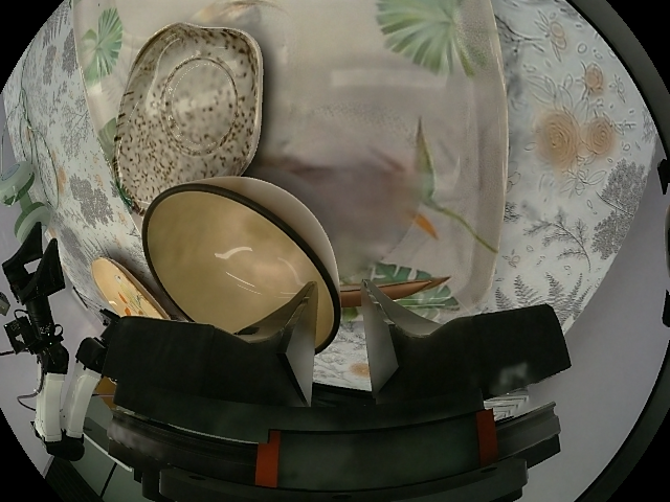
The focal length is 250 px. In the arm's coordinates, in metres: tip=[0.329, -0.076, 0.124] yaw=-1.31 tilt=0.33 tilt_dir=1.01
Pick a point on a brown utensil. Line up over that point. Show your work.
Brown utensil: pixel (407, 291)
Spot straight below the gripper: (349, 237)
Offset right in the image ≈ 0.045 m
Offset up in the image ≈ -0.043 m
Image right, in the arm's axes = (cos(yaw), sin(yaw)) = (cos(-1.31), sin(-1.31)) = (0.258, -0.966)
Image up, in the arm's axes = (-sin(yaw), cos(yaw)) = (0.966, 0.258)
Move = offset right * image right + offset up * image up = 0.045 * (0.258, -0.966) + (-0.043) * (0.966, 0.258) = (-0.030, -0.055) m
New position = tip + move = (0.329, -0.076) + (-0.030, -0.055) = (0.299, -0.131) m
Length of the move = sqrt((-0.030)^2 + (-0.055)^2) = 0.063 m
Lined up before moving (within 0.02 m)? 0.063 >= 0.02, so no
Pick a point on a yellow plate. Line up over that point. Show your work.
Yellow plate: pixel (127, 292)
Spot straight below the gripper: (349, 237)
Offset right in the image ≈ -0.358 m
Offset up in the image ≈ -0.127 m
Image right, in the arm's axes = (cos(yaw), sin(yaw)) = (cos(-1.31), sin(-1.31)) = (0.258, -0.966)
Image up, in the arm's axes = (-sin(yaw), cos(yaw)) = (0.966, 0.258)
Move = offset right * image right + offset up * image up = -0.358 * (0.258, -0.966) + (-0.127) * (0.966, 0.258) = (-0.215, 0.313) m
New position = tip + move = (0.329, -0.076) + (-0.215, 0.313) = (0.114, 0.237) m
Length of the move = sqrt((-0.215)^2 + 0.313^2) = 0.380 m
Lined up before moving (within 0.02 m)? 0.380 >= 0.02, so no
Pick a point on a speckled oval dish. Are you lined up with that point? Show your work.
Speckled oval dish: pixel (173, 103)
Spot straight below the gripper: (349, 237)
Offset right in the image ≈ -0.118 m
Offset up in the image ≈ 0.106 m
Image right, in the arm's axes = (cos(yaw), sin(yaw)) = (cos(-1.31), sin(-1.31)) = (0.258, -0.966)
Image up, in the arm's axes = (-sin(yaw), cos(yaw)) = (0.966, 0.258)
Move = offset right * image right + offset up * image up = -0.118 * (0.258, -0.966) + 0.106 * (0.966, 0.258) = (0.072, 0.141) m
New position = tip + move = (0.329, -0.076) + (0.072, 0.141) = (0.401, 0.065) m
Length of the move = sqrt(0.072^2 + 0.141^2) = 0.158 m
Lined up (within 0.02 m)? 0.158 >= 0.02, so no
